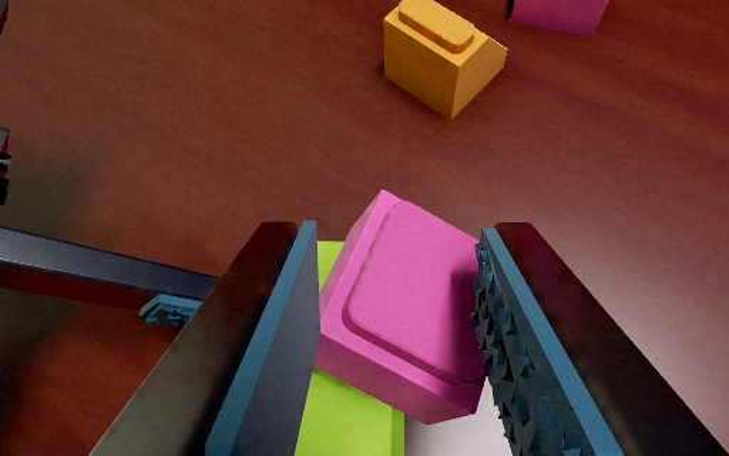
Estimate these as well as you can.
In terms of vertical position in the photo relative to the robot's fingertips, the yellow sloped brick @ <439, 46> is further up.
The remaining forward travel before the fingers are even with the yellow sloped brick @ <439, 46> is 10.9 cm.
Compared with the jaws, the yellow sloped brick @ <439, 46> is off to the right.
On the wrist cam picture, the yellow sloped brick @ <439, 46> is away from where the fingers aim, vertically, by 3.4 cm up.
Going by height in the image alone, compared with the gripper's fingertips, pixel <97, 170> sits higher.
